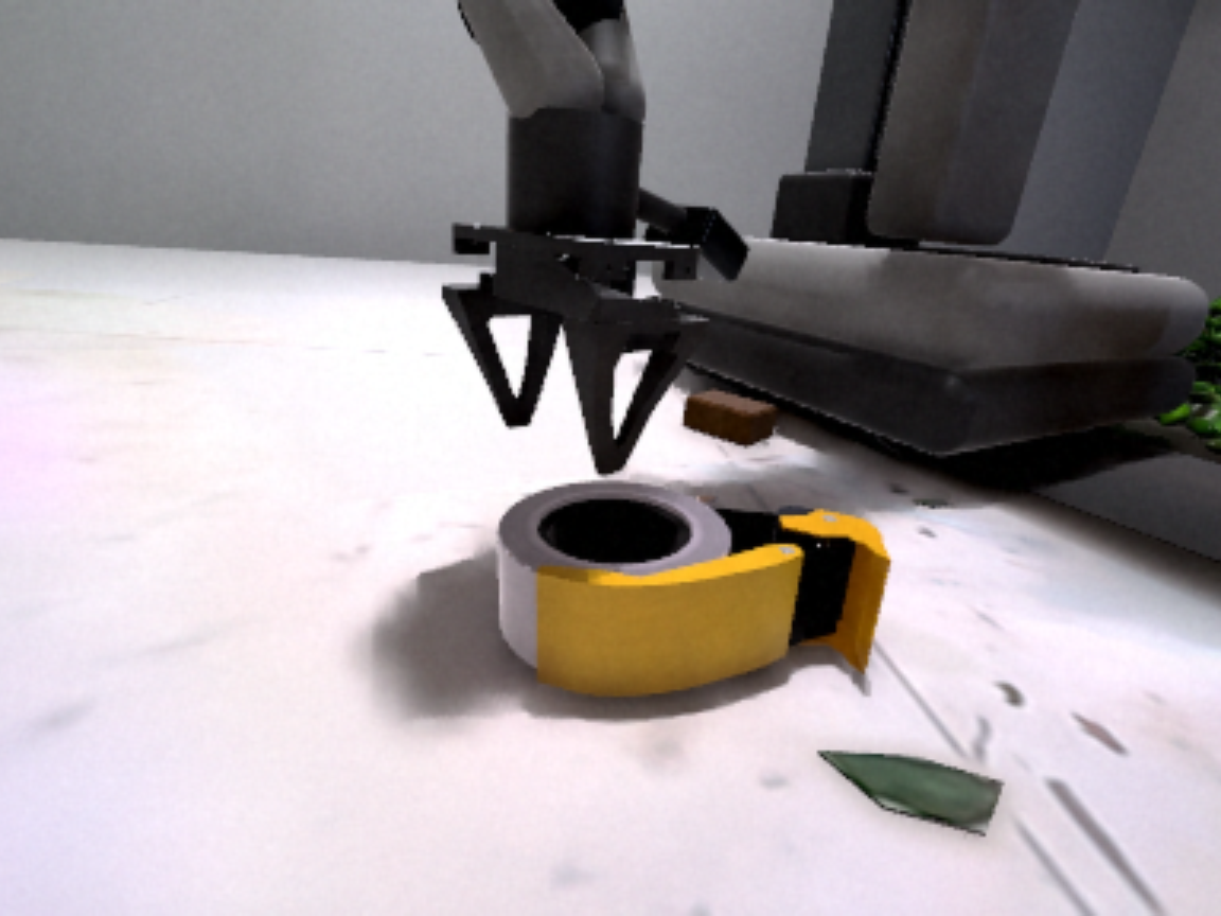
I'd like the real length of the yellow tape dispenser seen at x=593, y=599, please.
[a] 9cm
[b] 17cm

[b] 17cm

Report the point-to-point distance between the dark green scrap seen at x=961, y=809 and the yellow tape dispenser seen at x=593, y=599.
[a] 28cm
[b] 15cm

[b] 15cm

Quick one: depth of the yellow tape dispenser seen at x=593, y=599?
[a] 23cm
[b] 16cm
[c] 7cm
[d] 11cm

[a] 23cm

